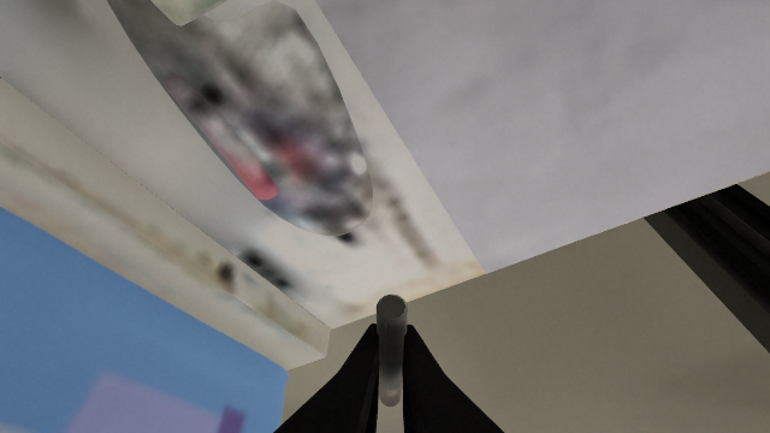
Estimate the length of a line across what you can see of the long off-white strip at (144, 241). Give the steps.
Physical size ~ 3.6 cm
Edges: (120, 274), (170, 207)
Size in the image = sqrt((170 - 120)**2 + (274 - 207)**2) = 84 px
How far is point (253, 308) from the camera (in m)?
0.156
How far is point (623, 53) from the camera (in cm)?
9.7
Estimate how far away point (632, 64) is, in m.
0.099
